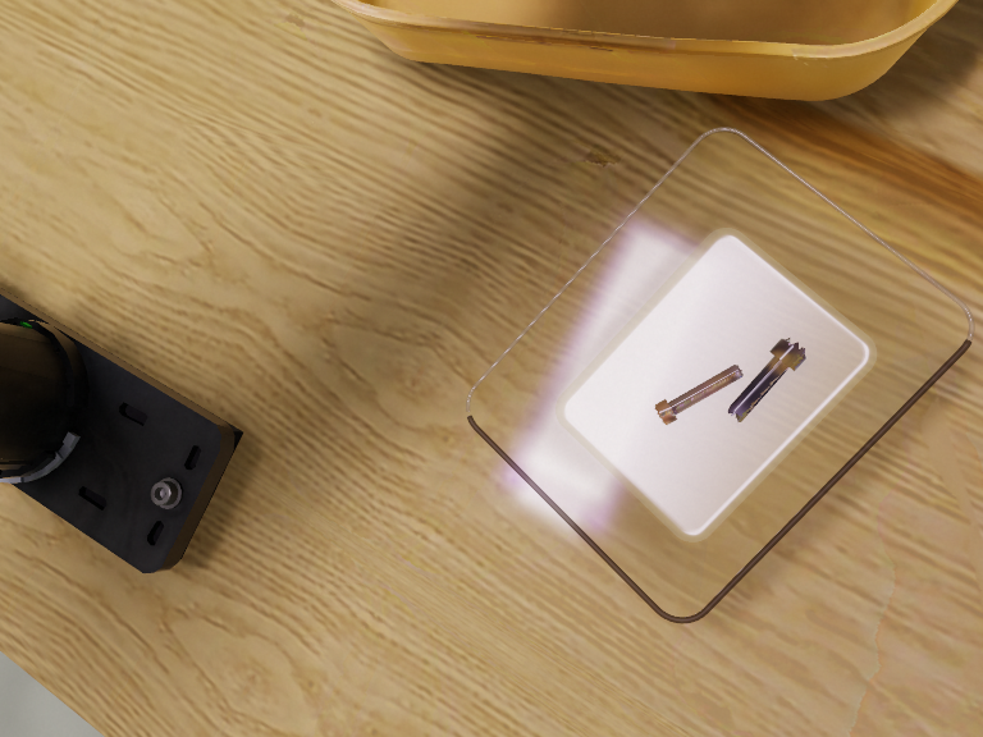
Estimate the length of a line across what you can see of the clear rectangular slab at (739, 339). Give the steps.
Real size ≈ 13.7 cm
Opposite edges: (564, 521), (856, 219)
Size in the image = √((856 - 564)² + (521 - 219)²) = 420 px
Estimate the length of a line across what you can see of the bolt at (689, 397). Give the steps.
Real size ≈ 3.4 cm
Opposite edges: (659, 416), (739, 368)
Size in the image = √((739 - 659)² + (416 - 368)²) = 93 px
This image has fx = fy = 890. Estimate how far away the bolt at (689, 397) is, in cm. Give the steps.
Depth = focal length × real size / size in the image = 890 × 3.4 / 93 = 32.5 cm
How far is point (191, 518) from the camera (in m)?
0.369
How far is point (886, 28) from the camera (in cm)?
33.2
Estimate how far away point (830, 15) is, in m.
0.339
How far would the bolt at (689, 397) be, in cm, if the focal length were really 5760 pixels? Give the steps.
Depth = focal length × real size / size in the image = 5760 × 3.4 / 93 = 210.6 cm
